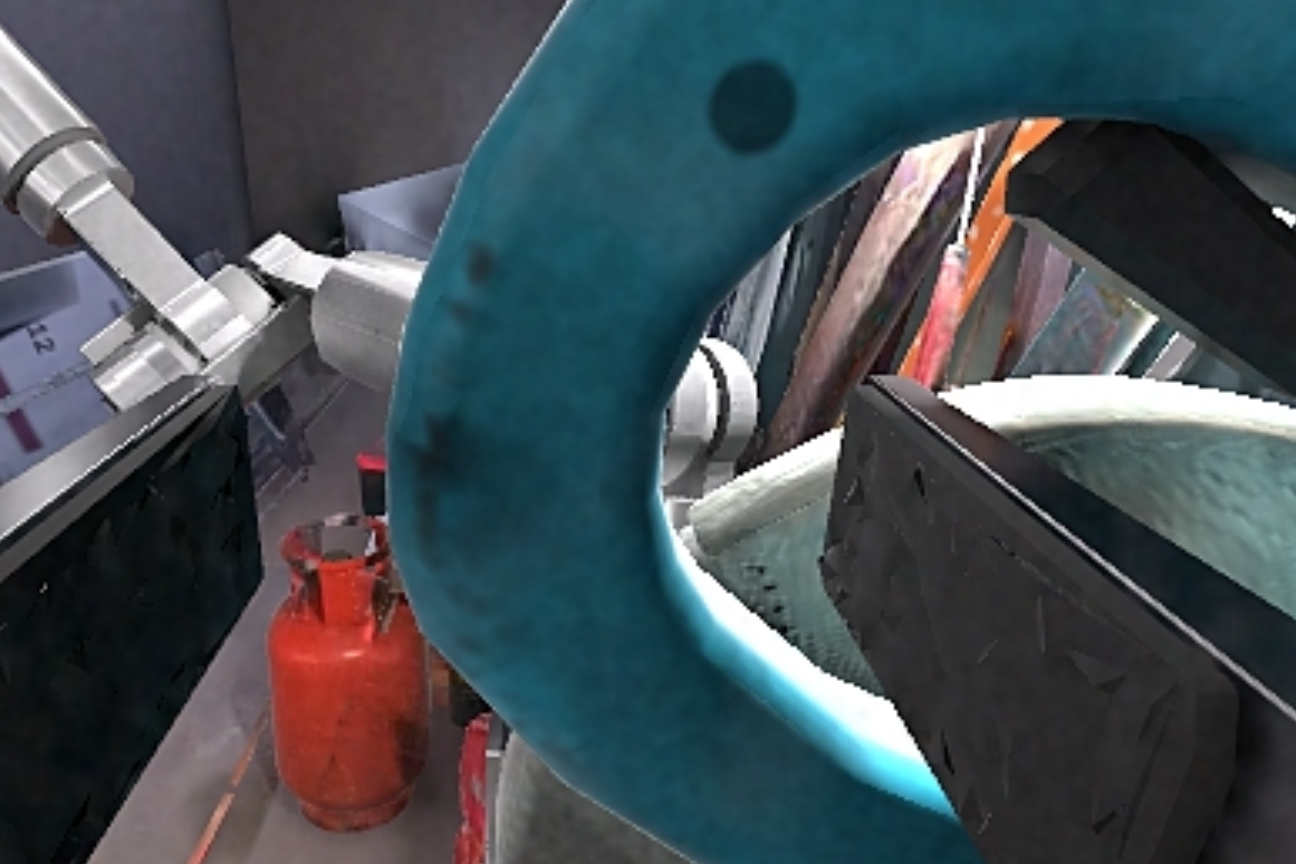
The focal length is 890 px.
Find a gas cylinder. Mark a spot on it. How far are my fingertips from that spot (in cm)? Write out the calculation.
Where the fingertips would meet: at (540, 486), depth ≈ 9.3 cm
Gas cylinder: at (380, 725), depth ≈ 157.7 cm
Ahead = object depth - fingertip depth = 157.7 - 9.3 = 148.4 cm
Right of the fingertips ≈ -25.0 cm
Down from the fingertips ≈ 40.4 cm
Distance = √(ahead² + right² + down²) = √(148.4² + (-25.0)² + 40.4²) = 155.8 cm
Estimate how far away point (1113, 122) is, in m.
0.095
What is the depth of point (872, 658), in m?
0.079
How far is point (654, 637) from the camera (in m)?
0.110
